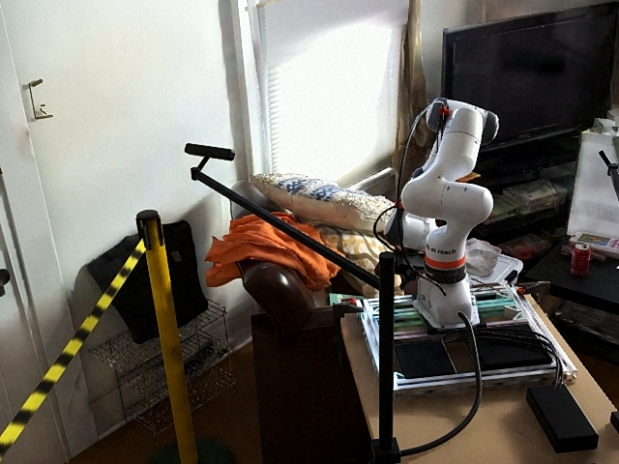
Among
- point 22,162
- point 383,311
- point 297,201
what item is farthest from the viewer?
point 297,201

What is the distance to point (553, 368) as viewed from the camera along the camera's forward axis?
6.576ft

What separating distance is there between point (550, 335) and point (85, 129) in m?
1.65

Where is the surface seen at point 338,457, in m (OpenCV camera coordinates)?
(0.106, 0.811, 2.746)

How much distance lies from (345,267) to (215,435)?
157.7 centimetres

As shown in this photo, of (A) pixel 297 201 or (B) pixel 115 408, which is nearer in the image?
(A) pixel 297 201

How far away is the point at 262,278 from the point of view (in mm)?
2399

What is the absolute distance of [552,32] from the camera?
3.82 meters

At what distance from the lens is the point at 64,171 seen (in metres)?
2.60

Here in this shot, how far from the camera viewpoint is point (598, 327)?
10.131ft

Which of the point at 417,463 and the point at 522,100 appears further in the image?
the point at 522,100

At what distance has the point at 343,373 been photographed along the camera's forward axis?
258.6 cm

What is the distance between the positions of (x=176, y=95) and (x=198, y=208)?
0.48 metres

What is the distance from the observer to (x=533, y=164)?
12.659 feet

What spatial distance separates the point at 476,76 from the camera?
3.66 m

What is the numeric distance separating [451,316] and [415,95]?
1.87m

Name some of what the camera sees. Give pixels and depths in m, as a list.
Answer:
- barrier post [161, 284]: 2.456 m

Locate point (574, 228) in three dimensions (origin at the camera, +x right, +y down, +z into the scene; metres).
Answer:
(1.156, -0.015, 3.330)
